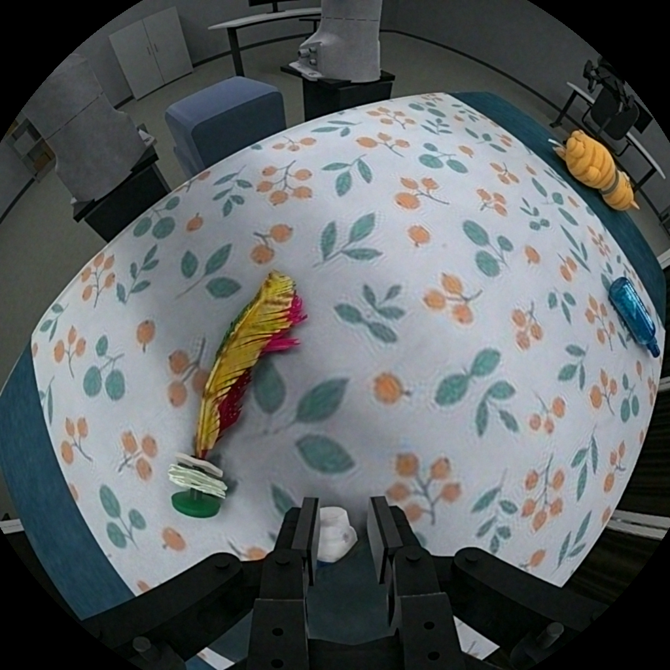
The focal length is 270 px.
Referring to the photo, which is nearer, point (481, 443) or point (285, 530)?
point (285, 530)

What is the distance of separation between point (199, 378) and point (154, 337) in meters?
0.064

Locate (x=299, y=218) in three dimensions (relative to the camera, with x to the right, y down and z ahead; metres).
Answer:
(-0.034, -0.115, 0.243)

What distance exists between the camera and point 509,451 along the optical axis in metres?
0.182

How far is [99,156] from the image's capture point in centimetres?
20.8

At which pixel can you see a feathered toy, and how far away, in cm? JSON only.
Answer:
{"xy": [197, 502], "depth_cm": 14.4}

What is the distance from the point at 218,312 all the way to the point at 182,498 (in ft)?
0.501

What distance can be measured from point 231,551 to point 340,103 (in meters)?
0.673

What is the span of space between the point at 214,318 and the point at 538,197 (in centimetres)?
45.1

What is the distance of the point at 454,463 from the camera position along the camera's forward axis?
180mm

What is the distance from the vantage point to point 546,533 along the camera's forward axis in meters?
0.153

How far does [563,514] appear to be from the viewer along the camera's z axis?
0.158 meters

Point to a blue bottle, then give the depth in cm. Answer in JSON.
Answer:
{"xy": [631, 303], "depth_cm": 19.6}

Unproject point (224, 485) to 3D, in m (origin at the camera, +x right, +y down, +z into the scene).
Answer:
(-0.078, 0.105, 0.155)

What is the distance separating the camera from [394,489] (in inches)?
6.87

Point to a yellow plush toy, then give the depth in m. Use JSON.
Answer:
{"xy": [580, 161], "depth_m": 0.264}

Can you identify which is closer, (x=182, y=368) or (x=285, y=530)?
(x=285, y=530)

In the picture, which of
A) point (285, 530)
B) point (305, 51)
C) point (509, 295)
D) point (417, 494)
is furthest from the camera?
point (305, 51)

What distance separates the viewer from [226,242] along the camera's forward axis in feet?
0.766

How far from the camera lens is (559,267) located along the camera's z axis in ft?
0.788
